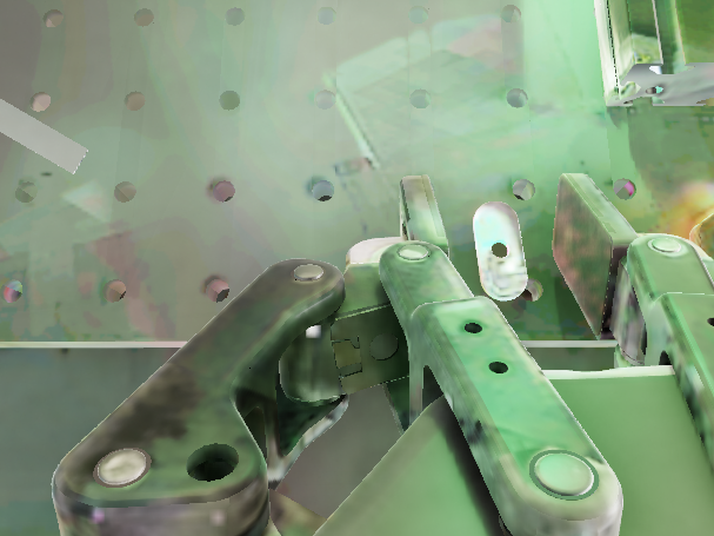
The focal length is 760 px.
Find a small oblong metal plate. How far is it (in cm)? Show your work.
Location: (494, 217)
Endpoints: (492, 201), (507, 300)
Apparent size = sqrt((507 - 492)**2 + (300 - 201)**2) = 100 px
Real size ~ 2.4 cm
Depth = focal length * real size / apparent size = 760 * 2.4 / 100 = 18.2 cm
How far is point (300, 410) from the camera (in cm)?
12.9
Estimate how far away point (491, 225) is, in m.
0.185
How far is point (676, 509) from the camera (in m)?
0.082
